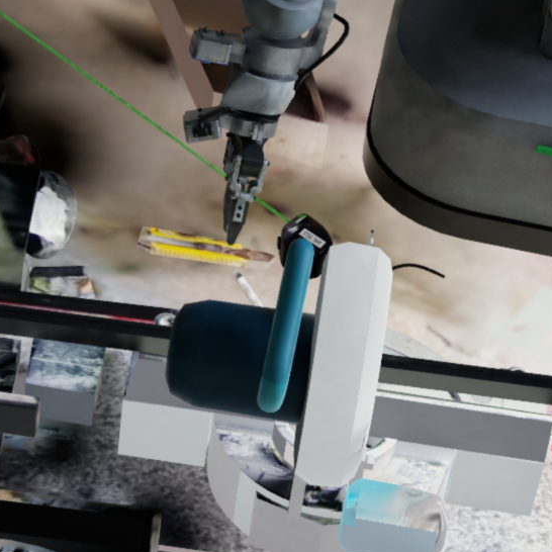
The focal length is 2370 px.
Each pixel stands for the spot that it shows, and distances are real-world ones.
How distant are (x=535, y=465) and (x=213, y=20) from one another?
0.893m

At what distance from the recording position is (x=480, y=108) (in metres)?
2.889

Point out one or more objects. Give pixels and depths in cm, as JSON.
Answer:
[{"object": "long yellow block", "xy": [199, 246], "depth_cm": 299.1}, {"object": "long black rail", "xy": [454, 380], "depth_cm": 269.4}]

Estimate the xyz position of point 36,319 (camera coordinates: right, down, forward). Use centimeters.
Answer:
(-27.3, 5.0, 270.7)

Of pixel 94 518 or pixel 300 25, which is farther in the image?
pixel 300 25

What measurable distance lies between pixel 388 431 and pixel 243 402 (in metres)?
0.353

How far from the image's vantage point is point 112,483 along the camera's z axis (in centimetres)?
267.9

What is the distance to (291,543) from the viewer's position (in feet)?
8.547

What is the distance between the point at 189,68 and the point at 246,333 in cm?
96.6

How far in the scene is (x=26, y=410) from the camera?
8.754 feet

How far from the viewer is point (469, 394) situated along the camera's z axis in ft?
8.931

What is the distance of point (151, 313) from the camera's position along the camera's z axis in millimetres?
2847

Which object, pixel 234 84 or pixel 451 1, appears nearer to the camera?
pixel 234 84

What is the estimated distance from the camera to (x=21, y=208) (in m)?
2.883

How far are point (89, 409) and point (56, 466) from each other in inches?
3.14

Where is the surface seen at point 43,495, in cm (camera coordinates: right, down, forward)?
(-24.0, 22.7, 244.6)

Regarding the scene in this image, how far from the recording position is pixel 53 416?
8.984 feet
